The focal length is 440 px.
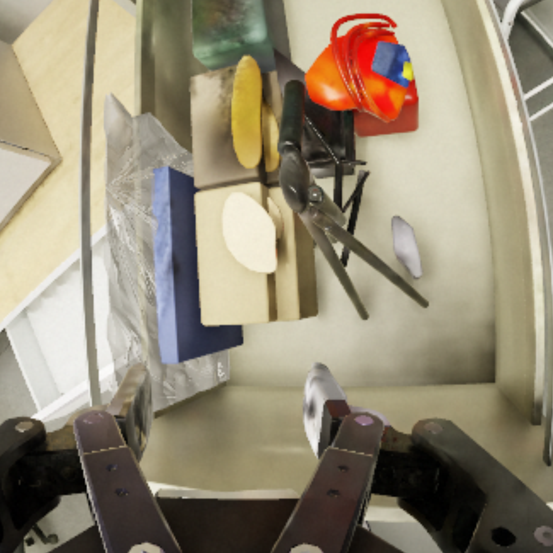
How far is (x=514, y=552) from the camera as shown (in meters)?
0.06

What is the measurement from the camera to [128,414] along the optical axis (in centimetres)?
11.8

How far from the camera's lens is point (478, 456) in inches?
3.70

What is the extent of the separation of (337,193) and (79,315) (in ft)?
2.55

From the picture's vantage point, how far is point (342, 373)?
0.47m

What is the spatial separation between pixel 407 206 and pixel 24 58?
38.33 inches

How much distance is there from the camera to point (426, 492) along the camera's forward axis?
0.11 m

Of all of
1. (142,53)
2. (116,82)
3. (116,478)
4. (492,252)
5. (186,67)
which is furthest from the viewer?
(116,82)

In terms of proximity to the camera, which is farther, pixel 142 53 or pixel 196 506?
pixel 142 53

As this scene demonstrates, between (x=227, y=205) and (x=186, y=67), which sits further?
(x=186, y=67)

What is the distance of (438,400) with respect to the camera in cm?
37.7

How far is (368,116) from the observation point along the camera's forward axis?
0.41 metres

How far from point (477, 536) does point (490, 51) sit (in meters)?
0.35

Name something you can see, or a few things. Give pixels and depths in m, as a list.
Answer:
- small black tripod (322, 218): 0.293 m
- clear bag (147, 315): 0.358 m
- small block (409, 250): 0.377 m

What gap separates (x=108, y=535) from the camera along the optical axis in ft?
0.20

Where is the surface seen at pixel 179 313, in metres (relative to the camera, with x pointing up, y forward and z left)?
(-0.032, 0.375, 0.084)

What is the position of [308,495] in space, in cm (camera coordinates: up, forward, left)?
(-4.1, 7.6, -0.7)

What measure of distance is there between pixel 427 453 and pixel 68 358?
101.0cm
